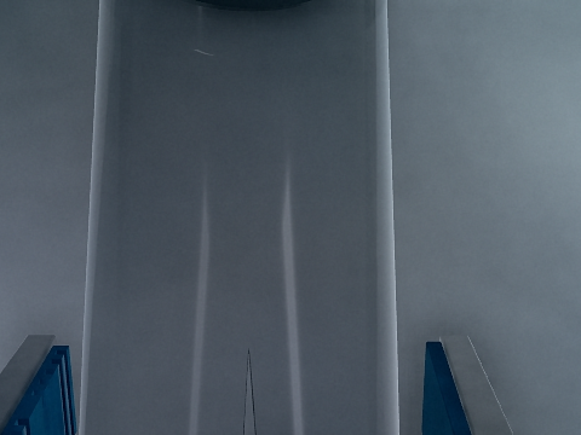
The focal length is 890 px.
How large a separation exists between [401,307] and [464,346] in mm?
38

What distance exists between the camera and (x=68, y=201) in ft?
0.73

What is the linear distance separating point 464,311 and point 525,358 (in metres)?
0.02

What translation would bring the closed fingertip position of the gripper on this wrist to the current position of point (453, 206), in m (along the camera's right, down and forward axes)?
(0.049, -0.038, 0.034)

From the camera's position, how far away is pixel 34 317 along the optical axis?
21.5 cm

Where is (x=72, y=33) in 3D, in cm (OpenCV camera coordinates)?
(-5.7, -4.8, 23.2)

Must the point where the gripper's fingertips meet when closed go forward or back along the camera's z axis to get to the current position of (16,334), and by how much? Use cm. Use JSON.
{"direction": "forward", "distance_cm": 2.8}

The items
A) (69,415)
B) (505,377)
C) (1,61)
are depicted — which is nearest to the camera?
(69,415)

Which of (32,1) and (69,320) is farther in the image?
(32,1)

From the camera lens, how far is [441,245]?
217 mm

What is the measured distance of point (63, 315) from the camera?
0.21m

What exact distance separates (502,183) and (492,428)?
0.285ft

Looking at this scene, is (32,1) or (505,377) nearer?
(505,377)

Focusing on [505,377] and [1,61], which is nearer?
[505,377]

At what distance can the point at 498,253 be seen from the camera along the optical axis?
0.711ft

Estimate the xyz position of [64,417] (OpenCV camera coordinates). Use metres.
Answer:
(-0.046, 0.040, 0.180)

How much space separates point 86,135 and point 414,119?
0.273 feet

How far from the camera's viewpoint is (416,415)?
8.19 inches

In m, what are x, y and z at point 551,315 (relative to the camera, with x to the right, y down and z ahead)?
(0.063, 0.024, 0.213)

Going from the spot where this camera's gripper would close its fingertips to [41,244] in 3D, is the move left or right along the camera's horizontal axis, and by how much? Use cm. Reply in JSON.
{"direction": "left", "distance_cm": 5.2}

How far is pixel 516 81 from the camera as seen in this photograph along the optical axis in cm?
22.7

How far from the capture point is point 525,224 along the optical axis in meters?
0.22

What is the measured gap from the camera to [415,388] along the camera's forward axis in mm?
209

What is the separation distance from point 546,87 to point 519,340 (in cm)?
6.5

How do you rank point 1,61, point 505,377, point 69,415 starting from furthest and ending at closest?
point 1,61 → point 505,377 → point 69,415

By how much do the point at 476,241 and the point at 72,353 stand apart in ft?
0.33

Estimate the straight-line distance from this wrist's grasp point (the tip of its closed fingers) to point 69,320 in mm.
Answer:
54
